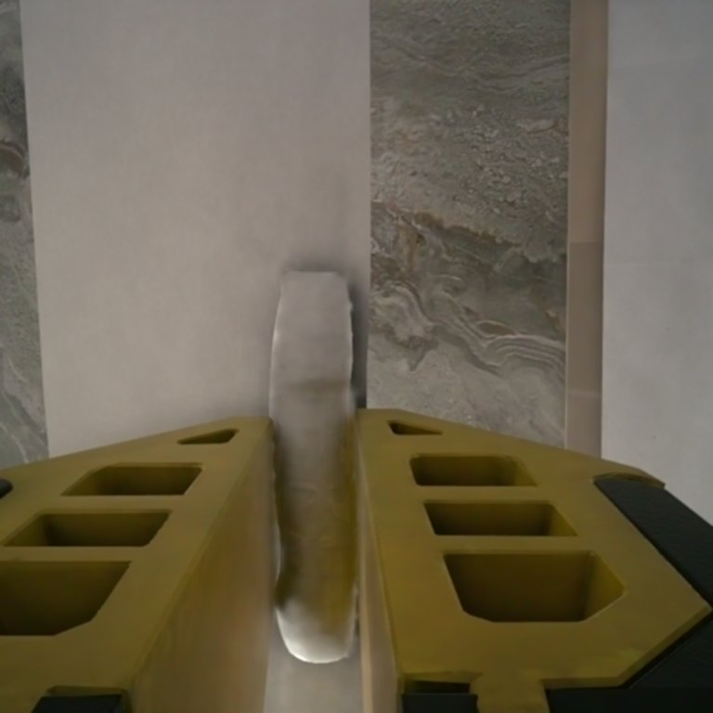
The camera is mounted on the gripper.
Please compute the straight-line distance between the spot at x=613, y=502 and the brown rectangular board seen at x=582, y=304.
28.4 cm.
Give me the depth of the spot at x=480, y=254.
36.0 cm.
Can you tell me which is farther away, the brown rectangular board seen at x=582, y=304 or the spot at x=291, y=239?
The brown rectangular board seen at x=582, y=304.
